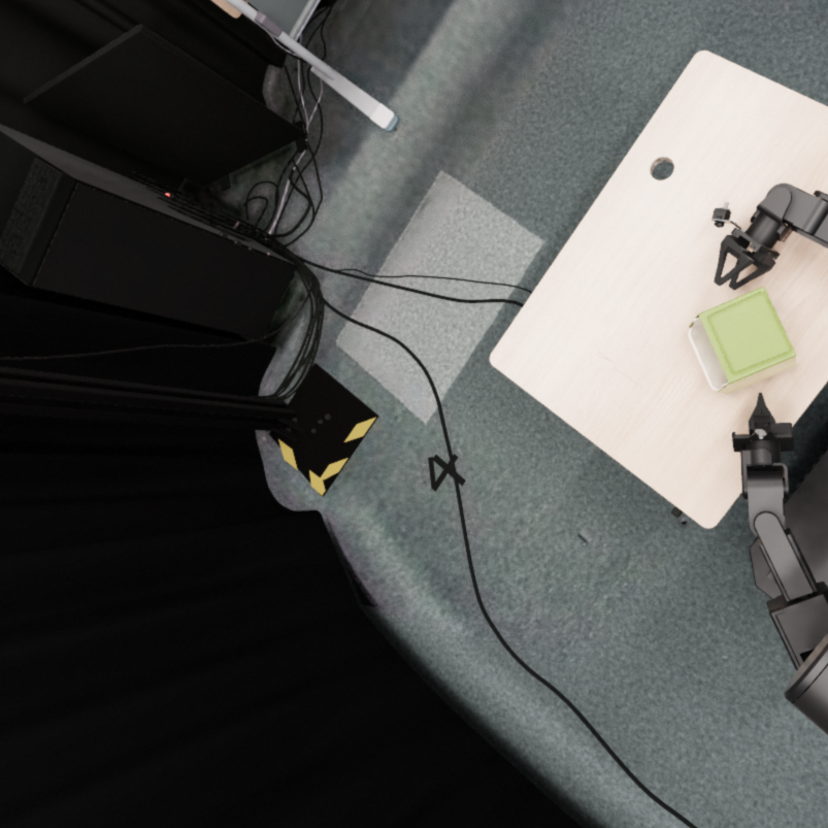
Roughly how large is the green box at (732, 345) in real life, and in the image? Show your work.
Real span: about 16.9 cm
Endpoints: (699, 360), (782, 324)
Apparent span = sqrt((782 - 699)^2 + (360 - 324)^2) = 90 px
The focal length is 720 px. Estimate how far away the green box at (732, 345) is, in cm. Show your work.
Depth = focal length * real span / apparent span = 720 * 16.9 / 90 = 135.2 cm
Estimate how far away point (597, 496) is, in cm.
210.9
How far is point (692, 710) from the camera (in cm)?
194.5
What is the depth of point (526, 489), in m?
2.20
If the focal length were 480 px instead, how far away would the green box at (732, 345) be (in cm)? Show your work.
Depth = focal length * real span / apparent span = 480 * 16.9 / 90 = 90.1 cm
